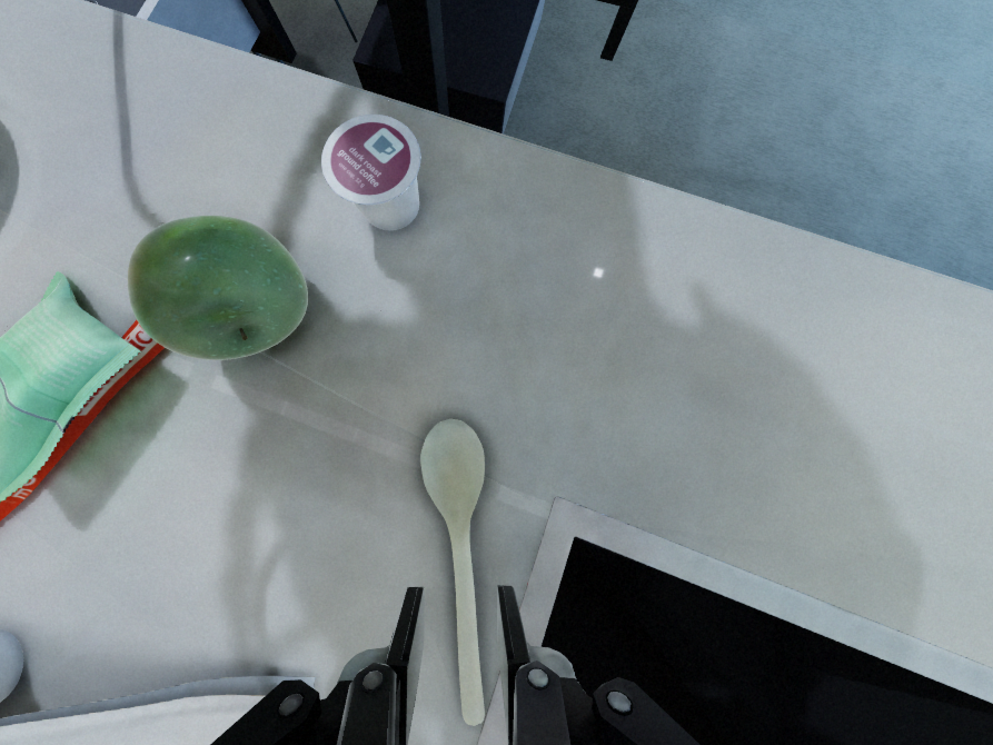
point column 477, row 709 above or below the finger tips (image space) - Below
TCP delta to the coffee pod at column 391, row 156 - Left 4 cm, up 20 cm, forward 1 cm
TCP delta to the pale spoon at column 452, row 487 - Left 1 cm, up 3 cm, forward 5 cm
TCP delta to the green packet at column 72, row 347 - Left 20 cm, up 10 cm, forward 3 cm
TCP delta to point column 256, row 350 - Left 11 cm, up 10 cm, forward 4 cm
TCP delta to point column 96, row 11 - Left 26 cm, up 35 cm, forward 6 cm
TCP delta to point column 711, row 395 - Right 14 cm, up 8 cm, forward 6 cm
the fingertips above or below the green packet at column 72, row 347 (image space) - Below
